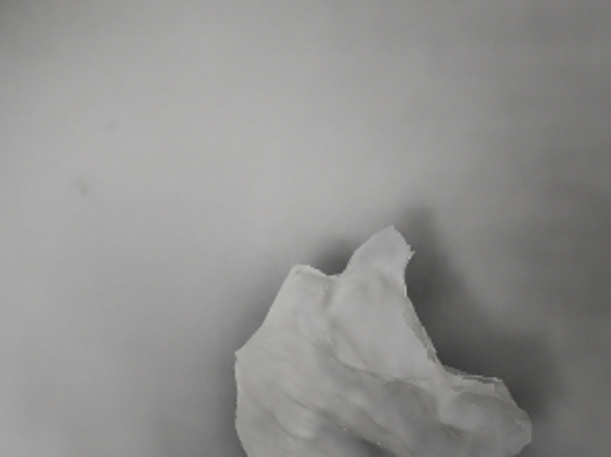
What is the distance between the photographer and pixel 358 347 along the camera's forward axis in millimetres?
143

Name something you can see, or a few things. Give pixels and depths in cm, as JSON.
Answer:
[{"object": "crumpled white tissue", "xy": [323, 407], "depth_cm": 14.9}]

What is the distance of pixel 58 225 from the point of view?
16.6 cm

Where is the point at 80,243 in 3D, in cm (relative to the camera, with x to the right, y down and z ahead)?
(-3.4, 0.2, 16.7)

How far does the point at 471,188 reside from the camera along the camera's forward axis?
0.162m

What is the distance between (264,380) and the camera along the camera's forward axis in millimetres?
156

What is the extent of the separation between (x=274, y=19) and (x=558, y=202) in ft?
0.163

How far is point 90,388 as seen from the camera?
17.1 cm

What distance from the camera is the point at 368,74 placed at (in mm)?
160

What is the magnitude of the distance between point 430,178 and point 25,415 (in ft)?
0.238

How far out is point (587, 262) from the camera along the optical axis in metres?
0.164

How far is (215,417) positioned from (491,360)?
0.142 ft

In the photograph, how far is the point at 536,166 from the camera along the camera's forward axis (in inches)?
6.35

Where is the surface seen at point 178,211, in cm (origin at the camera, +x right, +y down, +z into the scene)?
(-1.9, -0.3, 16.5)
